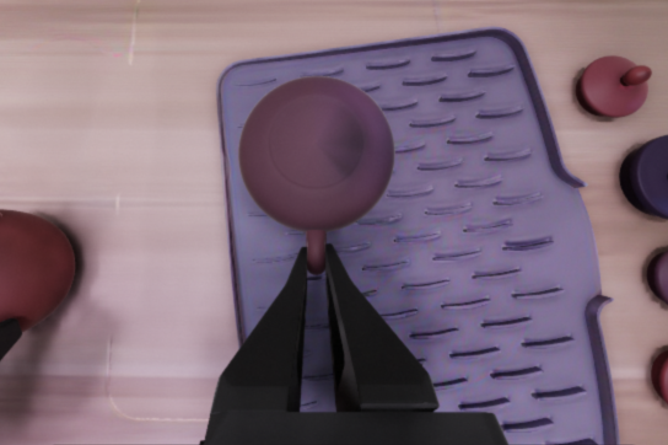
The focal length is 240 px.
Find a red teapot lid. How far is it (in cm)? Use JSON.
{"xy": [613, 86], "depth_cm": 16.4}
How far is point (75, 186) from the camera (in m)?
0.177
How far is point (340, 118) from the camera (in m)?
0.108
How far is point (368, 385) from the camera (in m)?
0.058
